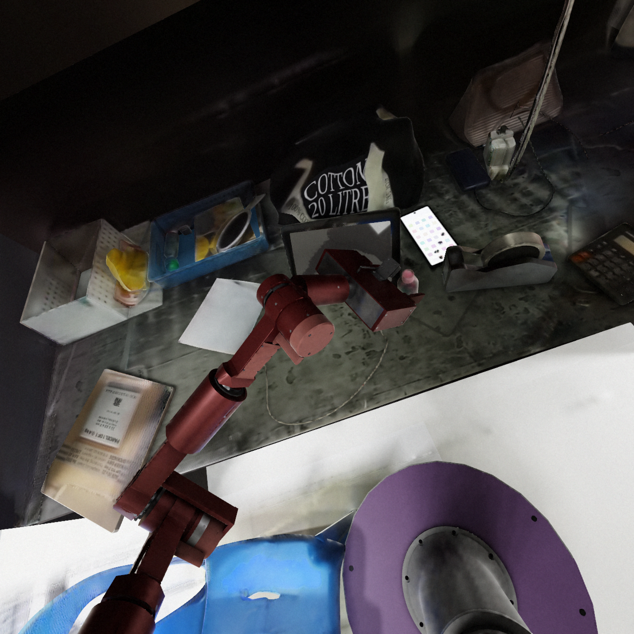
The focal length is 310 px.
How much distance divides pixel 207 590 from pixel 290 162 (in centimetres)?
108.7

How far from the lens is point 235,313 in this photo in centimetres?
76.4

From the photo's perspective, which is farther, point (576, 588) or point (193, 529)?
point (576, 588)

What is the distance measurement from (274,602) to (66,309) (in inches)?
34.31

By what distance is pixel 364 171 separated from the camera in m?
0.731

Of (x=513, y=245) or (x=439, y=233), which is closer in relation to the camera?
(x=513, y=245)

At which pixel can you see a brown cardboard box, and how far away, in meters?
(114, 403), 0.730 meters

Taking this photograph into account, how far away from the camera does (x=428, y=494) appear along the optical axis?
84.0 cm

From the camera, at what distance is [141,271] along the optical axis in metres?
0.841

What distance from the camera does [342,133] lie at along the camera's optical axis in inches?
27.15

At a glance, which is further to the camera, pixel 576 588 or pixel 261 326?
pixel 576 588

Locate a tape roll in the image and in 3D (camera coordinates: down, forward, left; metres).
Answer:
(511, 251), at (-0.116, 0.548, -0.347)

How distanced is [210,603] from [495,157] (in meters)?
1.280

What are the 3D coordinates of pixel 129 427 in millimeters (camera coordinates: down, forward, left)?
(249, 690, 421)

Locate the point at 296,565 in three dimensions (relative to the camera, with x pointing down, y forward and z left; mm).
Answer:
(594, 735, 48)

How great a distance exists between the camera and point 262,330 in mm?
377

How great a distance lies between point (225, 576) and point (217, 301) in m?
0.699

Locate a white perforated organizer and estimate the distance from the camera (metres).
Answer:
(97, 293), 0.775 metres

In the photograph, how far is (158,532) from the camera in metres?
0.411

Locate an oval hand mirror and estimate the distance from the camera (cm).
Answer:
(243,220), 82.2 cm

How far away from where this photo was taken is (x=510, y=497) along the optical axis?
2.603 feet
